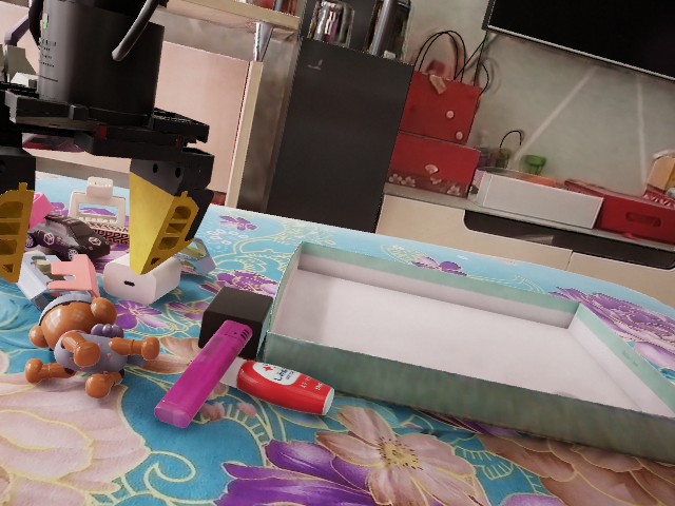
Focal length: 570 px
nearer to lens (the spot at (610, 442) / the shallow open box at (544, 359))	The spot at (610, 442)
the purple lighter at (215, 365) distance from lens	32 cm
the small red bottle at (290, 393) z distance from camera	33 cm
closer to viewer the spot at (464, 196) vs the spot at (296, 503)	The spot at (296, 503)
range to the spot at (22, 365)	32 cm
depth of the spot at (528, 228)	186 cm
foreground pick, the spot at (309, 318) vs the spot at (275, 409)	The spot at (275, 409)
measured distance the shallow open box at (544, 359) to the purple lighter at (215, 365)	30 cm
